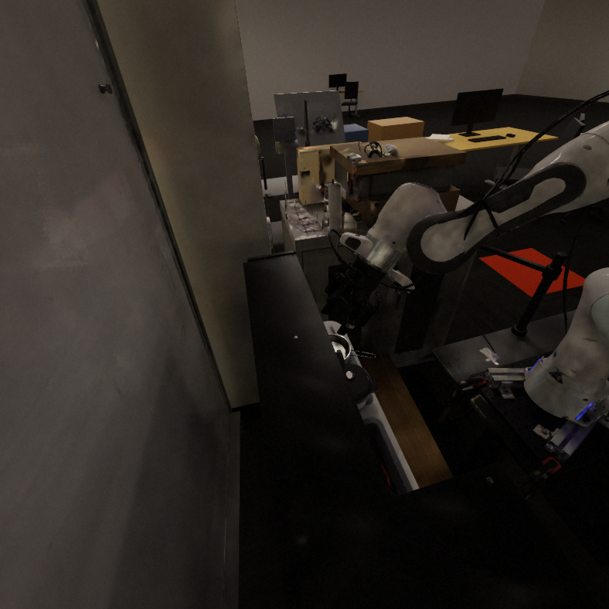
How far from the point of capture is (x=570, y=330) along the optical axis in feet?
2.398

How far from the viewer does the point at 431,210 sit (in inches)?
21.17

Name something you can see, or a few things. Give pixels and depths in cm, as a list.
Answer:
- light grey upright block (331,205): 114.2 cm
- brown slab (441,155): 107.2 cm

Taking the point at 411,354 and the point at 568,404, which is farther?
the point at 411,354

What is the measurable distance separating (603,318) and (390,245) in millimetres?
484

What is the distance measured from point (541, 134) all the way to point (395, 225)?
250 millimetres

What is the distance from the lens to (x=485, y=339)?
111.2 cm

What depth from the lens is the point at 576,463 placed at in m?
0.787

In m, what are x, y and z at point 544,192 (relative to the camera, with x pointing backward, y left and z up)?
(-0.406, -0.350, 0.166)

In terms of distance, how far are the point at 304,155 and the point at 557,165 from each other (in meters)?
1.078

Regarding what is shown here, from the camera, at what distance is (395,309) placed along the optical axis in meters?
1.577

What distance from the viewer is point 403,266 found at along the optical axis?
1386mm

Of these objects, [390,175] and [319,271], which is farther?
[319,271]

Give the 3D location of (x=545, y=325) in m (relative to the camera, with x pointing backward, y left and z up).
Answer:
(-1.148, -0.947, -0.073)

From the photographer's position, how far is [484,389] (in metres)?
0.949

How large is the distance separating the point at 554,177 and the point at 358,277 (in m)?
0.341

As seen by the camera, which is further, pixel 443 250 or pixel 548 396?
pixel 548 396

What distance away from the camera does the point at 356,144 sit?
4.114ft
